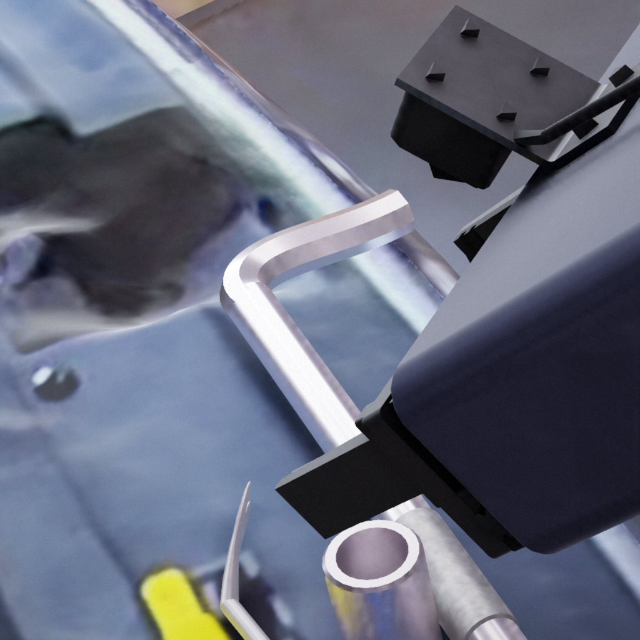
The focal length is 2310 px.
Question: Of pixel <398, 583> and pixel <560, 69>, which lies nearer to the camera?
Answer: pixel <560, 69>

Question: Of pixel <390, 582> and pixel <610, 103>, which lies nearer to the camera?
Answer: pixel <610, 103>

Question: Of pixel <447, 557> and pixel <529, 330>, which lies nearer to the camera?
Answer: pixel <529, 330>

